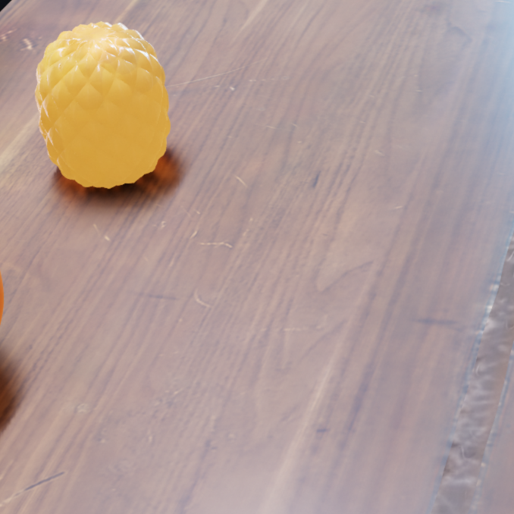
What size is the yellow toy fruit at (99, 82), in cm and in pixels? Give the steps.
Physical size ≈ 10.5 cm
Opposite edges: (92, 23), (113, 187)
Size in pixels = sqrt((113 - 92)^2 + (187 - 23)^2) = 165 px
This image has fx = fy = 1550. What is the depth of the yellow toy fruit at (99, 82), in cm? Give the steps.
Distance = focal length * physical size / size in pixels = 1550 * 10.5 / 165 = 98.6 cm
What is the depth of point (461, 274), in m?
0.852
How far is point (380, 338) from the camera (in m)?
0.817
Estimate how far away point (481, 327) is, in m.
0.809
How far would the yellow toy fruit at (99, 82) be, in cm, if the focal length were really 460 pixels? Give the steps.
Distance = focal length * physical size / size in pixels = 460 * 10.5 / 165 = 29.3 cm
